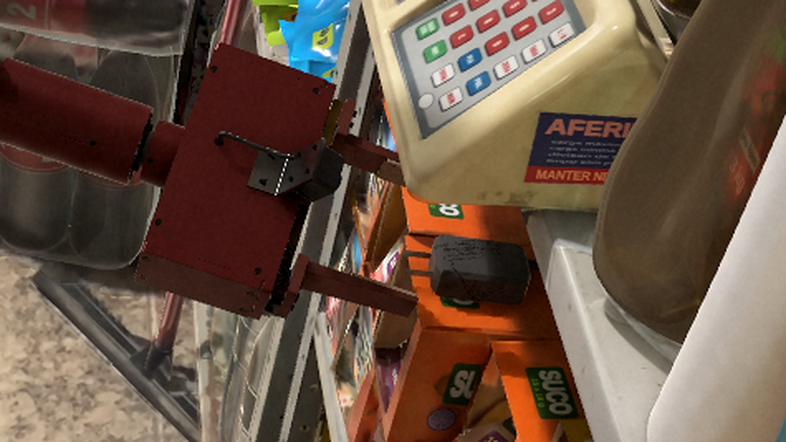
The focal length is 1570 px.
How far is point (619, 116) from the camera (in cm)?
75.0
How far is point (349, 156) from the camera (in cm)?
93.2
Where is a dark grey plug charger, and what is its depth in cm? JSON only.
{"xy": [462, 275], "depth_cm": 98.8}
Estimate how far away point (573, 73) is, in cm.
73.3
